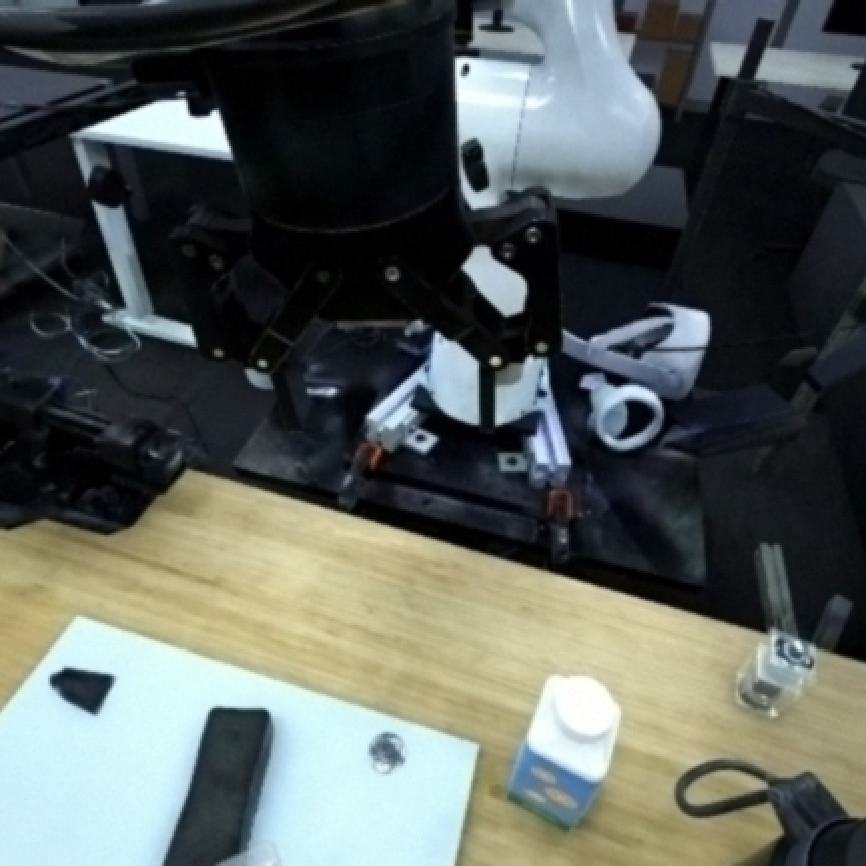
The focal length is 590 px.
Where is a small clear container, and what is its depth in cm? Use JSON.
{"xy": [758, 690], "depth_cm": 51.4}
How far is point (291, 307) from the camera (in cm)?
22.6
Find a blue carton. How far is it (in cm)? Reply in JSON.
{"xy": [558, 786], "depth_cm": 41.3}
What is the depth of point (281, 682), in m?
0.531
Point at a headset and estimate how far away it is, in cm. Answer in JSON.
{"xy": [666, 373], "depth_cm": 84.2}
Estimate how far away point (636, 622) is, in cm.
59.6
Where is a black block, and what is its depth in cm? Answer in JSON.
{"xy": [225, 746], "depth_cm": 46.3}
